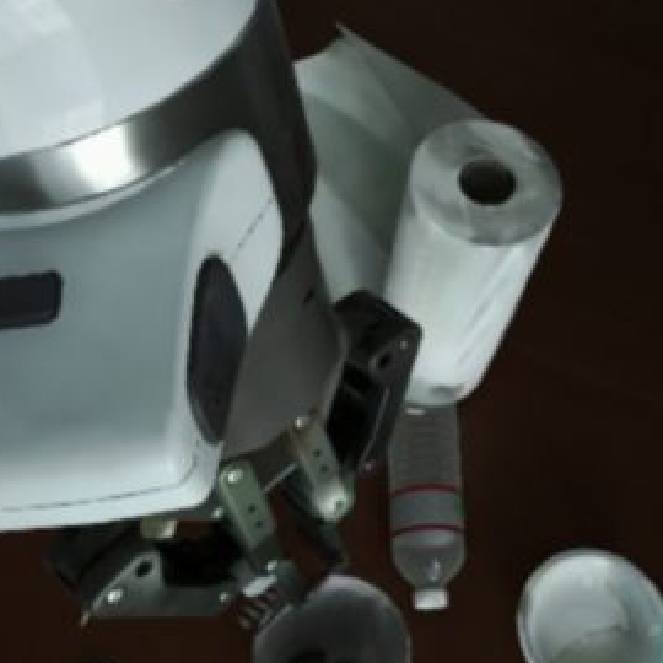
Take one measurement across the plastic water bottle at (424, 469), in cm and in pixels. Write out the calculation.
Physical span ≈ 18.0 cm
Edges: (422, 385), (429, 588)
Apparent span = √((429 - 422)² + (588 - 385)²) = 203 px
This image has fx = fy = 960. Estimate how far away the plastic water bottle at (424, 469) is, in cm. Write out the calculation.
Depth = focal length · physical span / apparent span = 960 · 18.0 / 203 = 85.1 cm
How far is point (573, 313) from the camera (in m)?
1.004
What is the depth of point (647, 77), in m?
1.158
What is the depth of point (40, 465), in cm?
15.2
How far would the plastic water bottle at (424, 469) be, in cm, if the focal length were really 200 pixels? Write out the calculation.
Depth = focal length · physical span / apparent span = 200 · 18.0 / 203 = 17.7 cm
